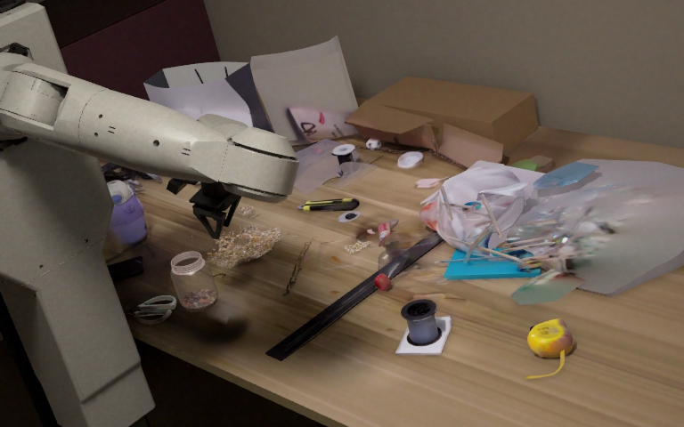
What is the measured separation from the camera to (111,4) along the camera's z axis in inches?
140.28

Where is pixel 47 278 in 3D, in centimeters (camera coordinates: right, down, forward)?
(-55.9, 12.4, 210.3)

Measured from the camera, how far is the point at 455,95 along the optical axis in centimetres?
285.0

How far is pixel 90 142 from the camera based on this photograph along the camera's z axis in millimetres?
1776

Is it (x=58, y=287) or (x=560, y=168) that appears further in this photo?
(x=560, y=168)

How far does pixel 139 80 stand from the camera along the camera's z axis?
3454 millimetres

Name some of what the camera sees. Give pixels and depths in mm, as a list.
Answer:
- clear jar (191, 270): 2325 mm
- brown cardboard box (477, 113): 2719 mm
- blue rectangular slab (459, 267): 2275 mm

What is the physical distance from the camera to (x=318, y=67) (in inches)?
111.65

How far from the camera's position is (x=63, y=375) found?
221.1 cm

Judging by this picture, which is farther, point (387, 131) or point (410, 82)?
point (410, 82)

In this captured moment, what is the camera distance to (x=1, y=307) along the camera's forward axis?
309.5 centimetres

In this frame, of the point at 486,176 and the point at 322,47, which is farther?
the point at 322,47

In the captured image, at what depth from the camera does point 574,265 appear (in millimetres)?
2168

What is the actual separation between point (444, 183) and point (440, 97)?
0.500 metres

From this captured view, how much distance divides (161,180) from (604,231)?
1.302m

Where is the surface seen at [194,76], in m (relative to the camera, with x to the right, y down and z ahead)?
(-0.374, -0.349, 2.805)

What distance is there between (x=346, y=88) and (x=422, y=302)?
960 mm

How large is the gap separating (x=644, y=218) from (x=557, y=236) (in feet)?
0.574
